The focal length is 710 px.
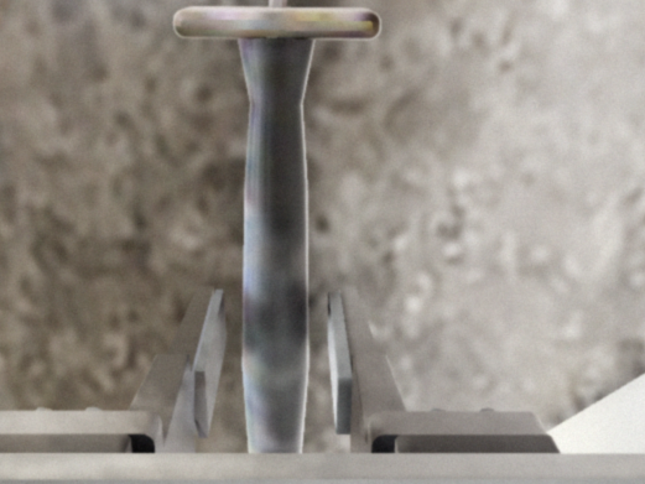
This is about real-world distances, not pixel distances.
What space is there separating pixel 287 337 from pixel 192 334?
2.7cm

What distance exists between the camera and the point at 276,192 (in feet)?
0.531

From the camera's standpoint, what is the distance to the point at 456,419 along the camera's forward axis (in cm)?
11.0

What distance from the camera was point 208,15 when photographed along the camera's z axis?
146 mm

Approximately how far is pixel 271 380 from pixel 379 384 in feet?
0.172

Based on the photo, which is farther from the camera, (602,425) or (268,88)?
(602,425)

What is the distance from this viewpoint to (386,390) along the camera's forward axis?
12.9 cm

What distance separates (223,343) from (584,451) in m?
0.107

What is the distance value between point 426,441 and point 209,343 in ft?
0.207

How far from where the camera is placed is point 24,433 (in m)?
0.104

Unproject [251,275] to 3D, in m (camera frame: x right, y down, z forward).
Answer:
(-0.017, 0.008, 0.171)

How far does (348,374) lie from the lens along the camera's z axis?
0.144m

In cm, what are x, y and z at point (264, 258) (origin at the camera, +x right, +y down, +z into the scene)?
(-1.4, 0.4, 16.7)

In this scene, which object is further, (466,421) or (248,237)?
(248,237)

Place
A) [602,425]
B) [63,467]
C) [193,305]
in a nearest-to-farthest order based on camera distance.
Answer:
[63,467], [193,305], [602,425]

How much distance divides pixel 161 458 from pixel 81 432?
0.057 ft

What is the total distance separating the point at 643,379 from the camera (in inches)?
8.49

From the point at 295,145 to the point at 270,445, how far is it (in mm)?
79

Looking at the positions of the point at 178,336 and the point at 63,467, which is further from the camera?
the point at 178,336

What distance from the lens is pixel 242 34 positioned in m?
0.148

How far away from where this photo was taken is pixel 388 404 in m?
0.125

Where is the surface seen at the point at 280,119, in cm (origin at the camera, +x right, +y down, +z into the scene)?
(-0.9, -2.7, 15.7)

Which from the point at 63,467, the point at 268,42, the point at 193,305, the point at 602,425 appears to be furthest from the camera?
the point at 602,425
